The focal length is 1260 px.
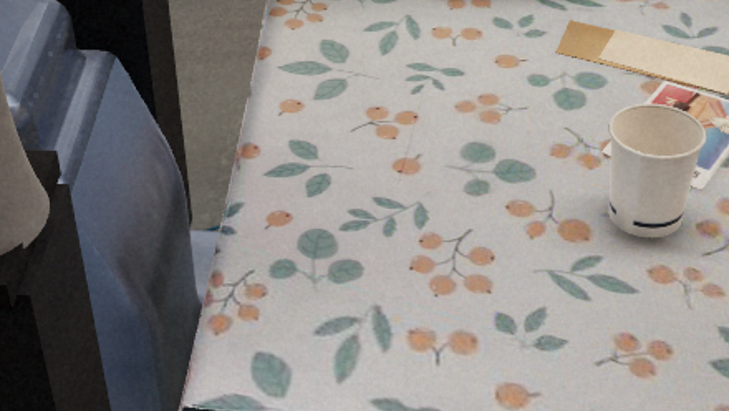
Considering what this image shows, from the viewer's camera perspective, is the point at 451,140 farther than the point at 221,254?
Yes

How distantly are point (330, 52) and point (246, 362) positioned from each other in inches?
16.76

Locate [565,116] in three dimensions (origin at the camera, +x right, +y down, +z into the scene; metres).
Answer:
(0.181, -0.080, 1.134)

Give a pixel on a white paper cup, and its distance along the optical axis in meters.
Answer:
(653, 146), 1.020 meters

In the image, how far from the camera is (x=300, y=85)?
46.17 inches

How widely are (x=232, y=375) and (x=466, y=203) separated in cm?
26.5

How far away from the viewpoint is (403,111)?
1.141 meters

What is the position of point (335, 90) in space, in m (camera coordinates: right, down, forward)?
(-0.027, -0.107, 1.167)

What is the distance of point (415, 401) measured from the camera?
0.861 metres

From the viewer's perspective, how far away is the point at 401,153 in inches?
42.91

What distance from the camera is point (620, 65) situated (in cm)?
119.9

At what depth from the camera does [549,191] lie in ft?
3.436

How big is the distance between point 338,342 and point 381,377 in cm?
4.6

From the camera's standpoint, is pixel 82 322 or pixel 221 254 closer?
pixel 221 254

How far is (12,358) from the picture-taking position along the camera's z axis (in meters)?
0.992

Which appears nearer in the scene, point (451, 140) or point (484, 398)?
point (484, 398)

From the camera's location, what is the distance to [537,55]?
47.91 inches

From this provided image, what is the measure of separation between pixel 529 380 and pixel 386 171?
0.859 ft
